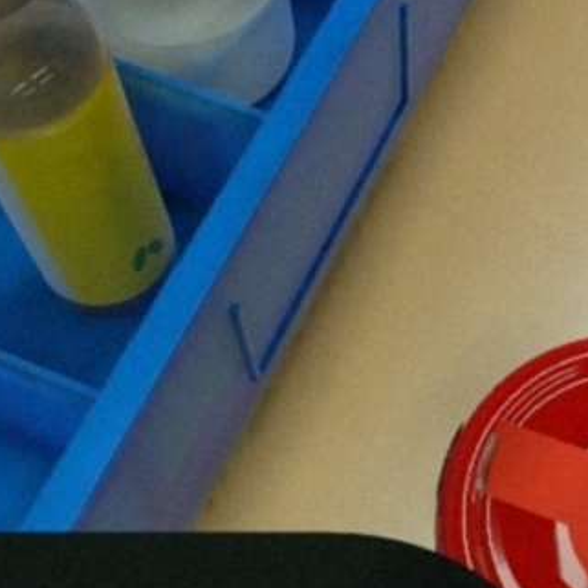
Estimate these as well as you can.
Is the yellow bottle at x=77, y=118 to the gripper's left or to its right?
Left.

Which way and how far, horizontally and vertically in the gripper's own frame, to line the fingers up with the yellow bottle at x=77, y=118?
Left by 3.8 inches / down by 0.4 inches.

